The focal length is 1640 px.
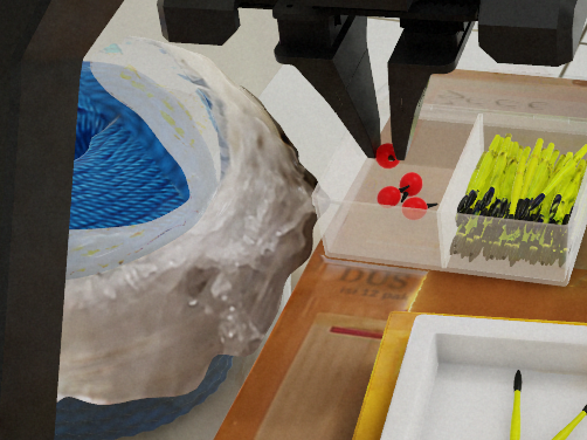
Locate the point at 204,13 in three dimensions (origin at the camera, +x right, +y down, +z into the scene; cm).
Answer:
(-3.9, -9.1, 72.4)

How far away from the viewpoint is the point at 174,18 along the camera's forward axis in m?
0.731

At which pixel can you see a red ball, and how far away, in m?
(386, 160), 0.772 m

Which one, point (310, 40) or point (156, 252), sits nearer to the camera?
point (310, 40)

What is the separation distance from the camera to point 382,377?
709mm

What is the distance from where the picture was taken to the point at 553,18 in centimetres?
67.7

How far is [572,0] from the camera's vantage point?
68.3 centimetres

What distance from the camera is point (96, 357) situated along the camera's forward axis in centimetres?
85.6

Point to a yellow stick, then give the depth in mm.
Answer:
[515, 416], 684 mm

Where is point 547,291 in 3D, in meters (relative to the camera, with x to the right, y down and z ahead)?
(0.121, 0.034, 0.782)

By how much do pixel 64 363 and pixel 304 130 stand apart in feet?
2.315

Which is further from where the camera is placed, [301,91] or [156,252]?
[301,91]

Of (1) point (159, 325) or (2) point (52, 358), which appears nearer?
(2) point (52, 358)

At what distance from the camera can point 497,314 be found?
0.773 meters

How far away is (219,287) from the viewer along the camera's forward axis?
2.845 feet

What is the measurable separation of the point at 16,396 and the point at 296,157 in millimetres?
494

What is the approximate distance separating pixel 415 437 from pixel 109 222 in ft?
0.810

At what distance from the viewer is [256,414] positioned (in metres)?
0.738

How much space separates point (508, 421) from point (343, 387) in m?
0.090
